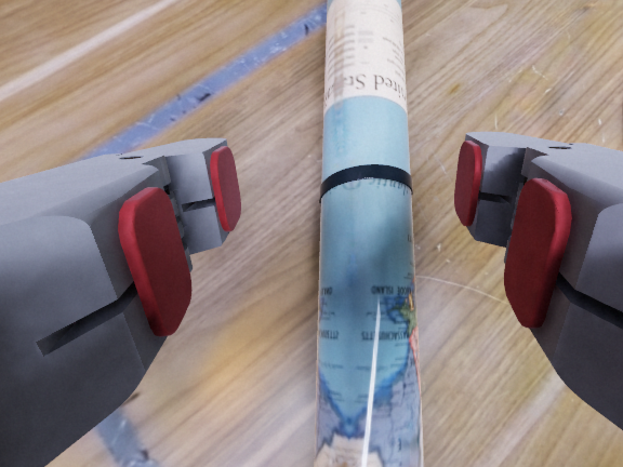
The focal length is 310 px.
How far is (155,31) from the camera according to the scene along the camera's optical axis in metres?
0.29

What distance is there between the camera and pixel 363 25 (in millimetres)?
213

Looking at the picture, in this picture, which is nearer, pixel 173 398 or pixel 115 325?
pixel 115 325

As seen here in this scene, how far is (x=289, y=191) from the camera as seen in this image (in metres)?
0.25

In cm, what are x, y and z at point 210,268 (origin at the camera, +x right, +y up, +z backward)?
(-7.2, -2.6, -23.9)

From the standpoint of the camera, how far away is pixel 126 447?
8.43 inches

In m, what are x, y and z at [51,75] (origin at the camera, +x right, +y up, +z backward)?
(-0.212, 0.131, -0.288)

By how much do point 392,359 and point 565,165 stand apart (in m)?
0.13

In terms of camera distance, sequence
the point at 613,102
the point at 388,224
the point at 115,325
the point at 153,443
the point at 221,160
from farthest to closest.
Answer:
the point at 613,102 > the point at 153,443 > the point at 388,224 > the point at 221,160 > the point at 115,325

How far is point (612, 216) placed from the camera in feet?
0.13

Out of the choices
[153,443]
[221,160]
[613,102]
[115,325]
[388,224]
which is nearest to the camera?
[115,325]

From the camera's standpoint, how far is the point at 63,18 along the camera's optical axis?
0.30 meters

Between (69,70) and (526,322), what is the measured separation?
0.37 meters

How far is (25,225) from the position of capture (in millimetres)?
47

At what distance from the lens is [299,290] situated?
0.759 feet

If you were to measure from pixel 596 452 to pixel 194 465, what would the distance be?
26.9 cm

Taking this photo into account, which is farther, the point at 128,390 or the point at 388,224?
the point at 388,224

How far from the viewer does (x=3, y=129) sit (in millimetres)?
277

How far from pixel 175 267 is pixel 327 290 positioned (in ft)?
0.38

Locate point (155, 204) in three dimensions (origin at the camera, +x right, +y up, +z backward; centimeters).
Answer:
(-3.2, 0.6, -7.0)

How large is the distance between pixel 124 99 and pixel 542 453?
412mm

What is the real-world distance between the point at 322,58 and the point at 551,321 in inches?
11.27

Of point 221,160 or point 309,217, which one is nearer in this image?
point 221,160
